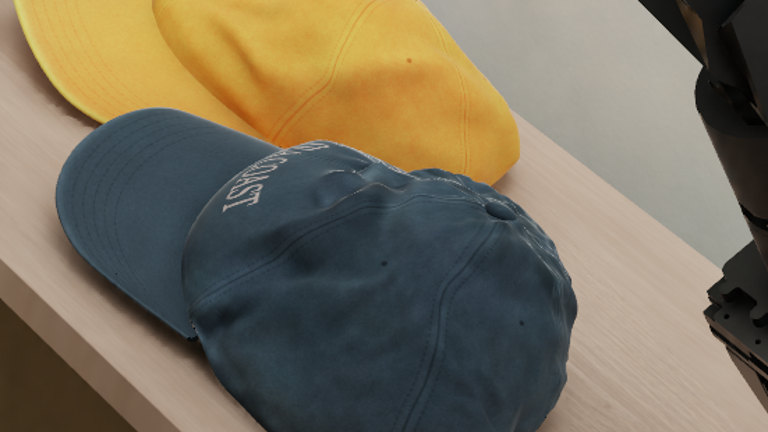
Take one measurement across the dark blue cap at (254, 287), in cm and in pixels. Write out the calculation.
True span ~ 22.2 cm
Endpoints: (68, 241), (565, 366)
Apparent span = sqrt((565 - 68)**2 + (366 - 241)**2) = 512 px
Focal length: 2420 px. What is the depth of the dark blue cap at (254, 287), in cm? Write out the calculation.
Depth = focal length * true span / apparent span = 2420 * 22.2 / 512 = 104.9 cm
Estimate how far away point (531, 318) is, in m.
1.023
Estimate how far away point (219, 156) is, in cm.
110.1
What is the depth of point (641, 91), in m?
1.421
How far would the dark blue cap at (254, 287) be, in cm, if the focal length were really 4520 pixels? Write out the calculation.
Depth = focal length * true span / apparent span = 4520 * 22.2 / 512 = 196.0 cm
